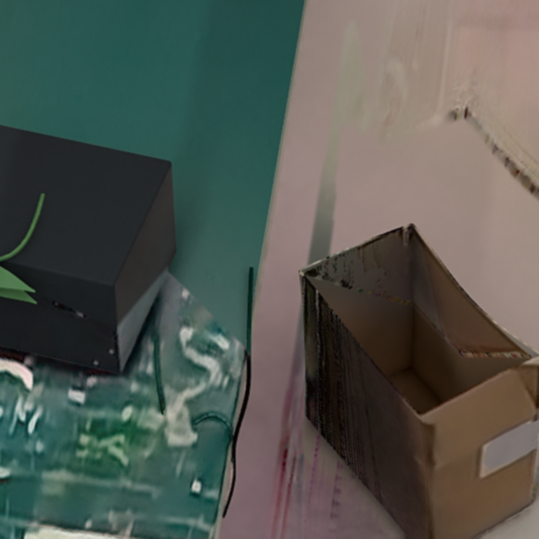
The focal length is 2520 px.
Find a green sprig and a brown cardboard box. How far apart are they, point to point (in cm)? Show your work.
Green sprig: pixel (6, 287), depth: about 210.6 cm
Brown cardboard box: pixel (395, 348), depth: about 307.3 cm
Offset in the image plane: about 42.3 cm
Depth offset = 307.3 - 210.6 = 96.7 cm
Distance = sqrt(offset in the image plane^2 + depth offset^2) = sqrt(42.3^2 + 96.7^2) = 105.5 cm
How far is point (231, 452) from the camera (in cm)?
212.9
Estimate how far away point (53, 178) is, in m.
2.194
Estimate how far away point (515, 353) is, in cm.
280.3
